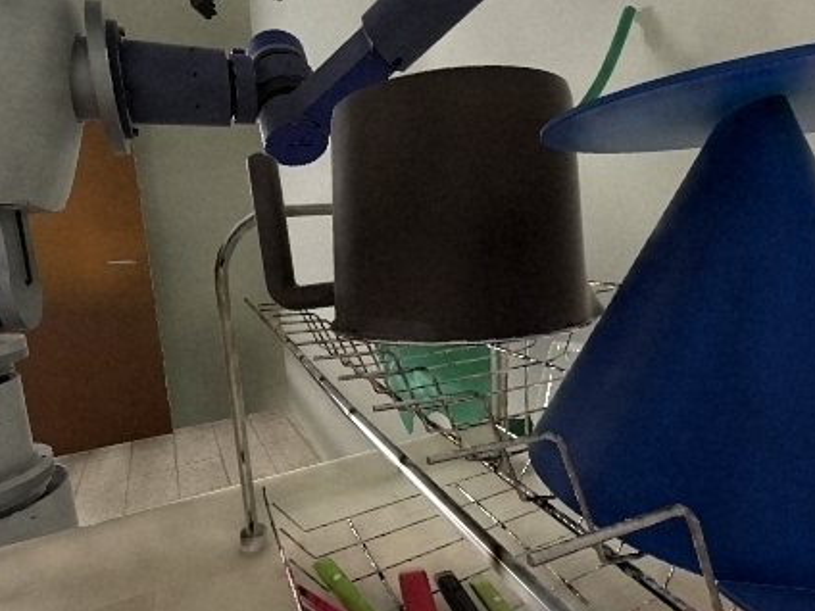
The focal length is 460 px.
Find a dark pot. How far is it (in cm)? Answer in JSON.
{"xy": [512, 268], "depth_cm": 20.2}
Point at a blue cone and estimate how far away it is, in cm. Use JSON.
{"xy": [700, 346], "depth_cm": 10.7}
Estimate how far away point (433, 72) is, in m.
0.196
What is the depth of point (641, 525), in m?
0.064
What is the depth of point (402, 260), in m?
0.208
